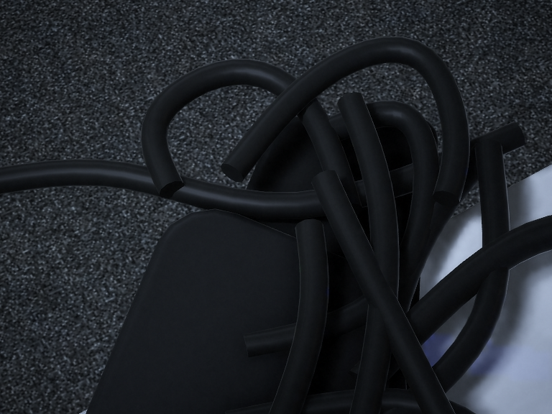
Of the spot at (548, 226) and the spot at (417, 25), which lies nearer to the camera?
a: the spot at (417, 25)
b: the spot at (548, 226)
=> b
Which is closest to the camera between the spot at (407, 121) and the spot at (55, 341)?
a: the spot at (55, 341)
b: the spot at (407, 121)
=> b
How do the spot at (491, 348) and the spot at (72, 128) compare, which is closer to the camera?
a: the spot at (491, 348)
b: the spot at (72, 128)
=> a
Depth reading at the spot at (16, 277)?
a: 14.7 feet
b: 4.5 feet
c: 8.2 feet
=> b
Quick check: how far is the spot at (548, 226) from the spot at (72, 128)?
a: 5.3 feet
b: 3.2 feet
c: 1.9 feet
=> b
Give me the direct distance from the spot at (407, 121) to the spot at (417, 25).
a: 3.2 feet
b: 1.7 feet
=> a
